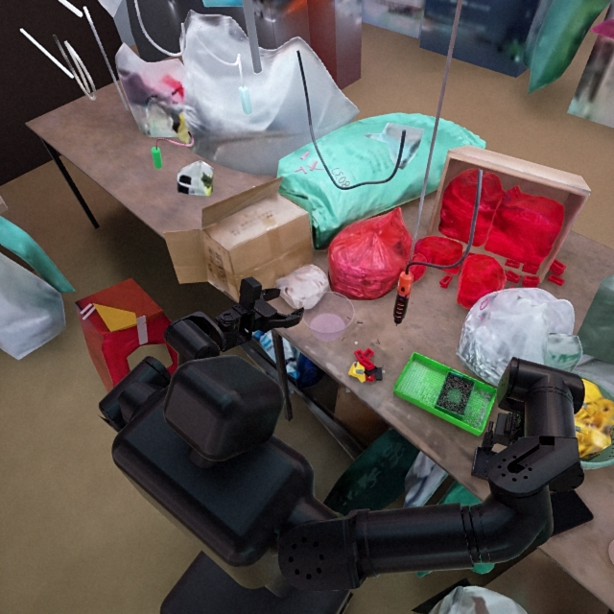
Depth reading at the cardboard box seen at (219, 250)? Use a full sentence.
Answer:
The photo places the cardboard box seen at (219, 250) at a depth of 4.7 ft.
Depth reading at the clear plastic tub seen at (325, 319)? Use a full sentence.
Answer:
The photo places the clear plastic tub seen at (325, 319) at a depth of 4.9 ft.
Depth reading at the red bag seen at (522, 238)? Use a full sentence.
Answer:
The photo places the red bag seen at (522, 238) at a depth of 4.8 ft.
Depth reading at the spot at pixel (192, 326)? Use a full sentence.
Answer:
The photo places the spot at pixel (192, 326) at a depth of 3.5 ft.
Depth reading at the spot at pixel (334, 536)? Use a full sentence.
Answer:
The photo places the spot at pixel (334, 536) at a depth of 2.1 ft.
Depth reading at the spot at pixel (132, 307)? Use a full sentence.
Answer:
The photo places the spot at pixel (132, 307) at a depth of 6.0 ft.
Camera-to-spot at pixel (198, 493) range? Use a full sentence.
Answer:
As far as I can tell, the spot at pixel (198, 493) is 2.3 ft from the camera.
